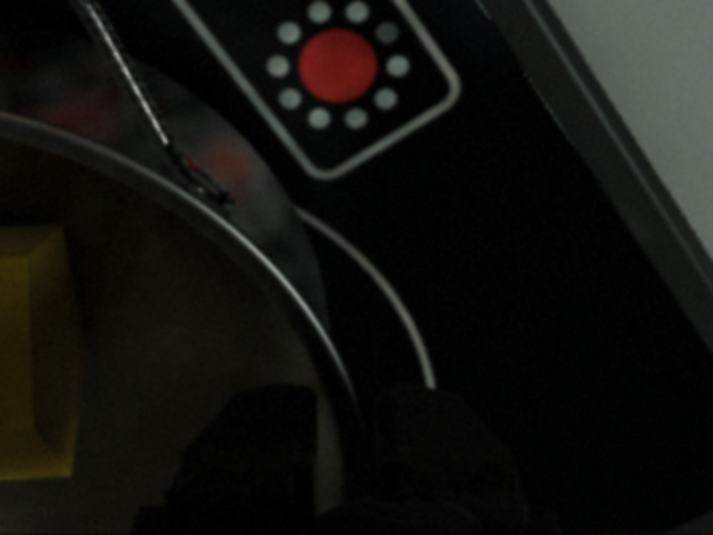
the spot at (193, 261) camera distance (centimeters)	23.5
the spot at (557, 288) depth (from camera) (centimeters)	24.1
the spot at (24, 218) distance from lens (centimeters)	23.1
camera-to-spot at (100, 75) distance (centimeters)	19.7
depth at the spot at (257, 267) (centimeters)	17.7
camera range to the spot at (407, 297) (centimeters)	24.1
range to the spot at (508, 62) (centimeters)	22.0
